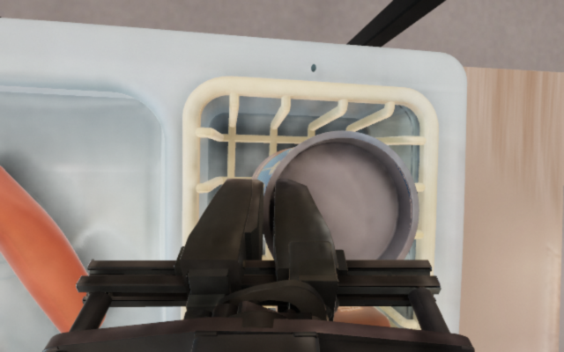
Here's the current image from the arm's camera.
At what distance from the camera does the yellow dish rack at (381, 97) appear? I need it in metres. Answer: 0.177
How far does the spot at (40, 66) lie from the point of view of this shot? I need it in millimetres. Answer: 158
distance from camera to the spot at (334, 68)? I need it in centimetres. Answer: 18.2
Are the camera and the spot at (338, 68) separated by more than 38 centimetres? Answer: no
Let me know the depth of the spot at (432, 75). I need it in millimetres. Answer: 192
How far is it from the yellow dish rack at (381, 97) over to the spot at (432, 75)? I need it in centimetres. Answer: 3.8
